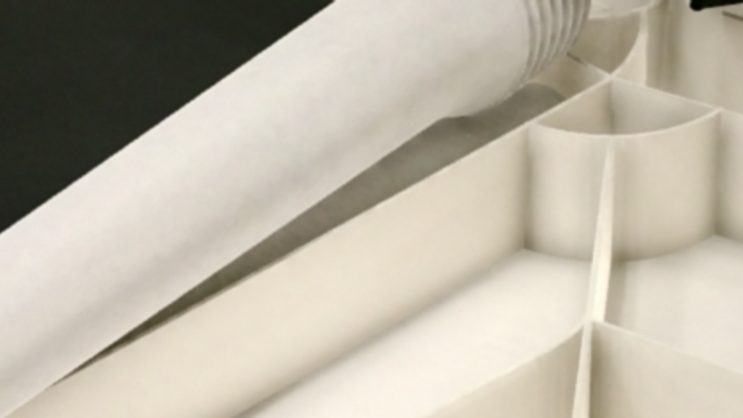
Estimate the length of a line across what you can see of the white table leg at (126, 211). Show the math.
Physical span ≈ 3.6 cm
Edge pixels: (97, 166), (180, 295)
Apparent span = sqrt((180 - 97)^2 + (295 - 166)^2) = 153 px
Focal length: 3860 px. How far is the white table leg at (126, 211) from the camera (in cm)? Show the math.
Distance = focal length * physical span / apparent span = 3860 * 3.6 / 153 = 90.8 cm
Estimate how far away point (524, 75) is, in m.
1.020
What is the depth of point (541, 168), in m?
1.012
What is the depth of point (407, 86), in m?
0.972
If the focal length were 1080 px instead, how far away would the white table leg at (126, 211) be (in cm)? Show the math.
Distance = focal length * physical span / apparent span = 1080 * 3.6 / 153 = 25.4 cm
